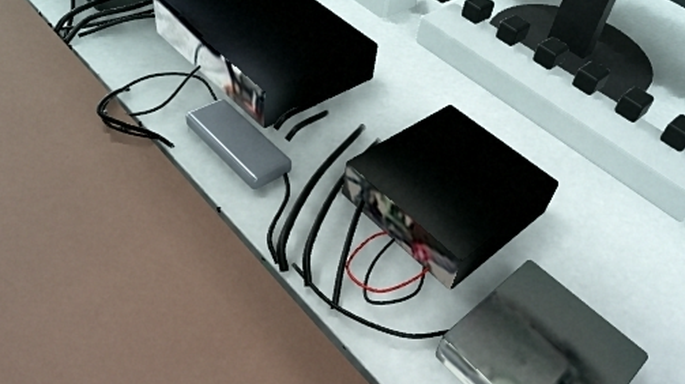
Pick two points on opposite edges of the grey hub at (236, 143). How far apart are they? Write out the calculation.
Actual size ~ 4.1 cm
Endpoints: (221, 159), (254, 126)
Size in pixels = sqrt((254 - 221)**2 + (159 - 126)**2) = 47 px
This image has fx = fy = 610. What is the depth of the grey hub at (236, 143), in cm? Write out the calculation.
Distance = focal length * actual size / size in pixels = 610 * 4.1 / 47 = 53.2 cm
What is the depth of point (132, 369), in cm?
37.0
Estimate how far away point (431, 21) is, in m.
0.66
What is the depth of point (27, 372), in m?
0.36
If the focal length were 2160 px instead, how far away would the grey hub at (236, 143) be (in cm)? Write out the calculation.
Distance = focal length * actual size / size in pixels = 2160 * 4.1 / 47 = 188.4 cm
